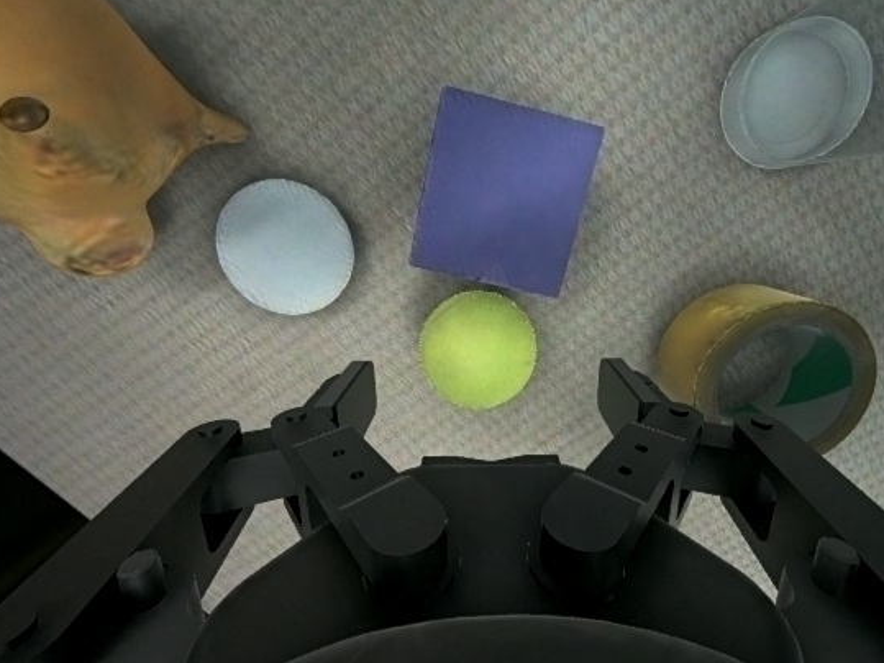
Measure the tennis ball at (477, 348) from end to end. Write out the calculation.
Real size ≈ 6.2 cm
Endpoints: (463, 406), (492, 292)
Size in the image = √((492 − 463)² + (406 − 292)²) = 118 px
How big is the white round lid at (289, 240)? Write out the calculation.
Real size ≈ 7.6 cm
Endpoints: (239, 291), (329, 201)
Size in the image = √((329 − 239)² + (291 − 201)²) = 127 px
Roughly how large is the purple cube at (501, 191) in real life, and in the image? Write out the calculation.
Real size ≈ 7.2 cm
Endpoints: (478, 280), (524, 106)
Size in the image = √((524 − 478)² + (280 − 106)²) = 180 px
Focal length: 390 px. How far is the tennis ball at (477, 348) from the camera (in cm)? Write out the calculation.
Distance = focal length × real size / size in the image = 390 × 6.2 / 118 = 20.5 cm
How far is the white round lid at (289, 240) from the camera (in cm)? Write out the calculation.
Distance = focal length × real size / size in the image = 390 × 7.6 / 127 = 23.3 cm
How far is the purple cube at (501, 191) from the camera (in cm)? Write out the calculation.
Distance = focal length × real size / size in the image = 390 × 7.2 / 180 = 15.6 cm
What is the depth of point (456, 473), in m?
0.082
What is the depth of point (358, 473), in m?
0.073
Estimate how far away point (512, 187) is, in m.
0.163
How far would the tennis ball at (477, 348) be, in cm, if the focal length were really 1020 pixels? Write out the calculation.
Distance = focal length × real size / size in the image = 1020 × 6.2 / 118 = 53.6 cm
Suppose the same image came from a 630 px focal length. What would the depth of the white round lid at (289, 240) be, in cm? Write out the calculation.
Distance = focal length × real size / size in the image = 630 × 7.6 / 127 = 37.7 cm
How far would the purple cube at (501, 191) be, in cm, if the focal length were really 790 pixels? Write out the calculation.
Distance = focal length × real size / size in the image = 790 × 7.2 / 180 = 31.6 cm
